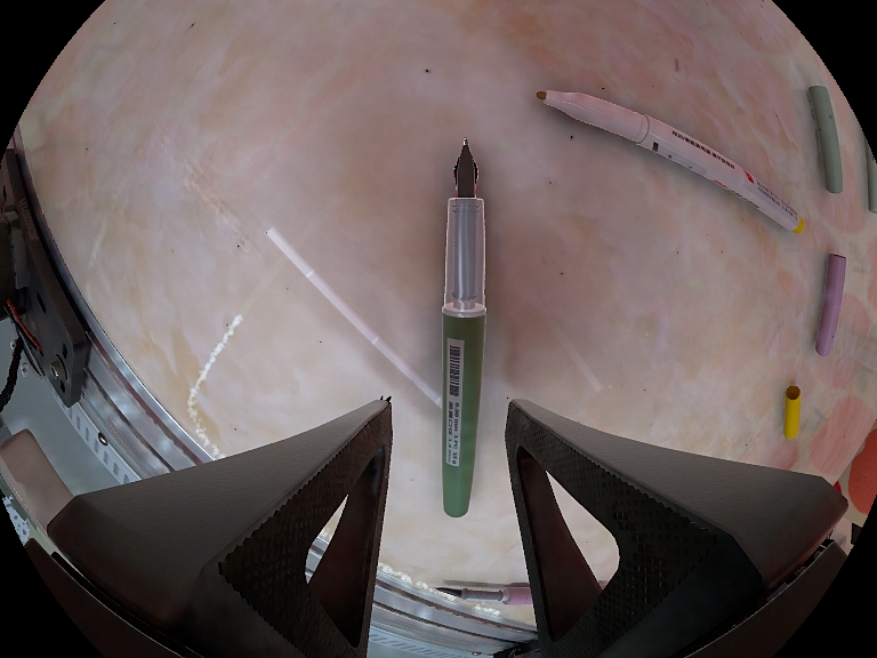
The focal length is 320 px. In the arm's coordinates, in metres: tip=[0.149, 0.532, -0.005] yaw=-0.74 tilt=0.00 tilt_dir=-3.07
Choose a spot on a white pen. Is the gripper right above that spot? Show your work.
White pen: at (666, 136)
Spot straight below the gripper: (448, 406)
Offset right in the picture ≈ 0.061 m
Offset up in the picture ≈ 0.081 m
Picture right, in the arm's axes = (cos(yaw), sin(yaw)) = (cos(-0.74), sin(-0.74)) = (0.738, -0.674)
Picture up, in the arm's axes = (-sin(yaw), cos(yaw)) = (0.674, 0.738)
Move = offset right * picture right + offset up * picture up = 0.061 * (0.738, -0.674) + 0.081 * (0.674, 0.738) = (0.100, 0.019) m
New position = tip + move = (0.149, 0.532) + (0.100, 0.019) = (0.249, 0.551) m
Distance to move = sqrt(0.100^2 + 0.019^2) = 0.102 m
Lined up (within 0.02 m)? 0.102 >= 0.02, so no
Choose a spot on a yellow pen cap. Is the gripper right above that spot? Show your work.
Yellow pen cap: at (788, 418)
Spot straight below the gripper: (448, 406)
Offset right in the picture ≈ 0.204 m
Offset up in the picture ≈ -0.033 m
Picture right, in the arm's axes = (cos(yaw), sin(yaw)) = (cos(-0.74), sin(-0.74)) = (0.738, -0.674)
Picture up, in the arm's axes = (-sin(yaw), cos(yaw)) = (0.674, 0.738)
Move = offset right * picture right + offset up * picture up = 0.204 * (0.738, -0.674) + (-0.033) * (0.674, 0.738) = (0.128, -0.162) m
New position = tip + move = (0.149, 0.532) + (0.128, -0.162) = (0.277, 0.370) m
Distance to move = sqrt(0.128^2 + (-0.162)^2) = 0.206 m
Lined up (within 0.02 m)? 0.206 >= 0.02, so no
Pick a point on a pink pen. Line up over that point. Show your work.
Pink pen: at (479, 592)
Spot straight below the gripper: (448, 406)
Offset right in the picture ≈ 0.019 m
Offset up in the picture ≈ -0.134 m
Picture right, in the arm's axes = (cos(yaw), sin(yaw)) = (cos(-0.74), sin(-0.74)) = (0.738, -0.674)
Picture up, in the arm's axes = (-sin(yaw), cos(yaw)) = (0.674, 0.738)
Move = offset right * picture right + offset up * picture up = 0.019 * (0.738, -0.674) + (-0.134) * (0.674, 0.738) = (-0.076, -0.112) m
New position = tip + move = (0.149, 0.532) + (-0.076, -0.112) = (0.073, 0.420) m
Distance to move = sqrt((-0.076)^2 + (-0.112)^2) = 0.135 m
Already lined up (within 0.02 m)? 0.135 >= 0.02, so no
